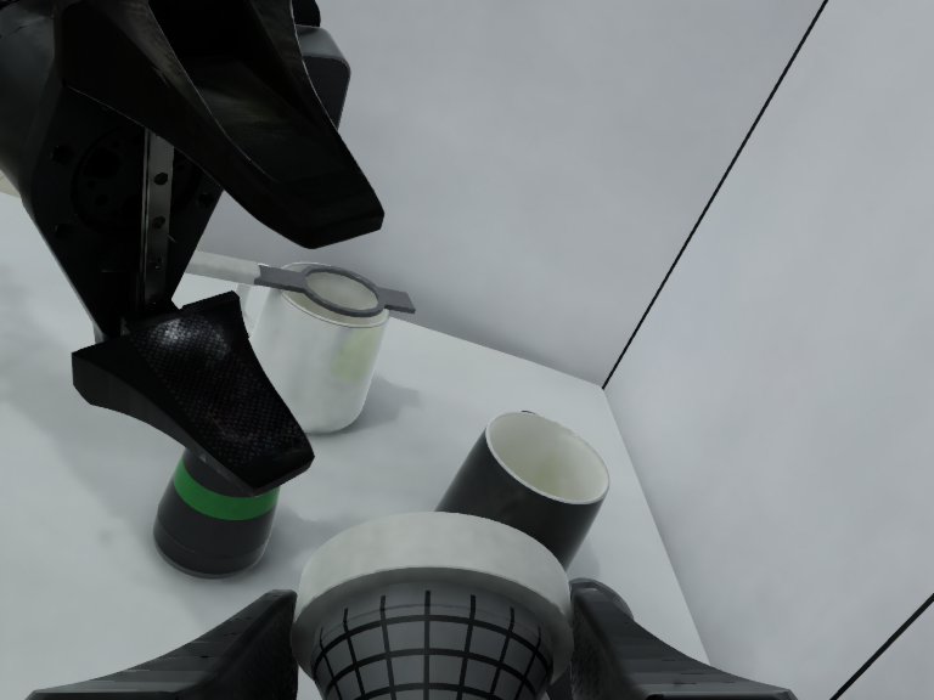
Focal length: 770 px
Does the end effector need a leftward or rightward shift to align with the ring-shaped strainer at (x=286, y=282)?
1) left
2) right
1
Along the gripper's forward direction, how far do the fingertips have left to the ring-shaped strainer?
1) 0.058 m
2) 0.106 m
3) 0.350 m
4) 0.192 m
3
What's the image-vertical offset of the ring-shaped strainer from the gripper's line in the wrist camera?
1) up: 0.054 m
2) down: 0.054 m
1
